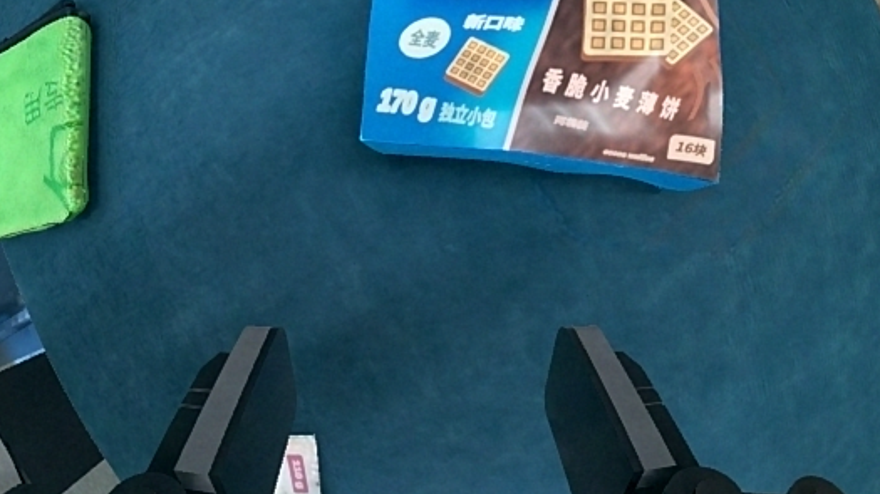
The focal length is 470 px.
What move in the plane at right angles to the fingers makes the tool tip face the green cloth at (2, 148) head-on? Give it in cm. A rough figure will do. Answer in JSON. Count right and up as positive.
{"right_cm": -29, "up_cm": 3}
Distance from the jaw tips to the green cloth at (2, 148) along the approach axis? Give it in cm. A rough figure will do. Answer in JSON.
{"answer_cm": 18}
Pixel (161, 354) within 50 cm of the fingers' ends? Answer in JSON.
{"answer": true}
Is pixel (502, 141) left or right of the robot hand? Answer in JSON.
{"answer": "right"}
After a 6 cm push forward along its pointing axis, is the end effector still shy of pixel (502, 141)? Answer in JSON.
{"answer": true}
